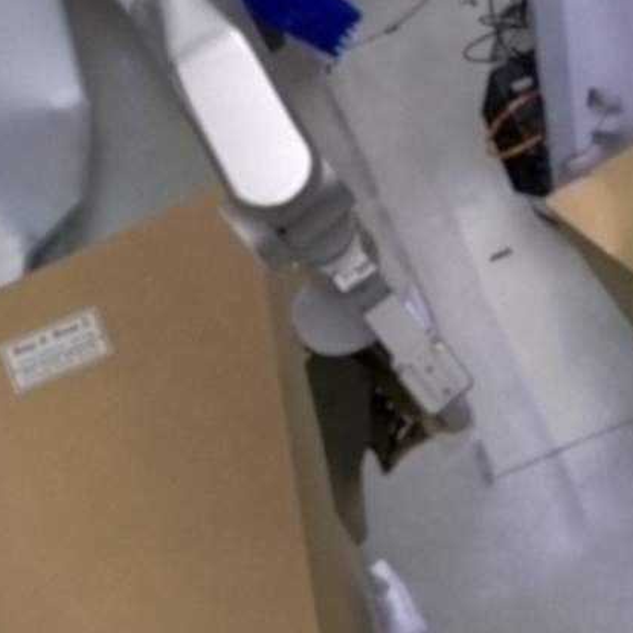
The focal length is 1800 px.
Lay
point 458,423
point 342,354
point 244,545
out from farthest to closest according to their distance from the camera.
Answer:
1. point 244,545
2. point 458,423
3. point 342,354

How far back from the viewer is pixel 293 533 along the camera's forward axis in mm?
1602

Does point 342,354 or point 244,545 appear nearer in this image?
point 342,354

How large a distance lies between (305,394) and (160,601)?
28.5 centimetres

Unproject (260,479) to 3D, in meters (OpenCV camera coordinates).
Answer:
(-0.049, 0.143, 1.626)

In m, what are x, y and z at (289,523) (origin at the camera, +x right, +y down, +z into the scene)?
(-0.023, 0.180, 1.605)

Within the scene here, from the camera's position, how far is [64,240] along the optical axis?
2.124m

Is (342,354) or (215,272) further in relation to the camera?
(215,272)

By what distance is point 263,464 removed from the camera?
163.0cm

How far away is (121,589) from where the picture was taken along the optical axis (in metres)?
1.614

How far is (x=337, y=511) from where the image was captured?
4.829 ft

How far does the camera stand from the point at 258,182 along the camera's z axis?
117.4cm

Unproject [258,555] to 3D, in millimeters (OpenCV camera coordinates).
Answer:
(-49, 206, 1601)

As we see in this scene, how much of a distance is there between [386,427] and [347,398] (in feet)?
0.221

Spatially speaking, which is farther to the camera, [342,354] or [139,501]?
[139,501]

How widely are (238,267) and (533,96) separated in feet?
1.375

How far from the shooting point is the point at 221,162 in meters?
1.183

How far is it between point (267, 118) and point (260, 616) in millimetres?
553

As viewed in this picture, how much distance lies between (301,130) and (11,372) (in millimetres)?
618

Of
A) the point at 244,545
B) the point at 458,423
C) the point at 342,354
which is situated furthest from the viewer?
the point at 244,545

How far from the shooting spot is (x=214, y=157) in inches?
46.76

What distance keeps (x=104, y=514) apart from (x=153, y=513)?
44 mm

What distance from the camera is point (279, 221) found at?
120.8cm
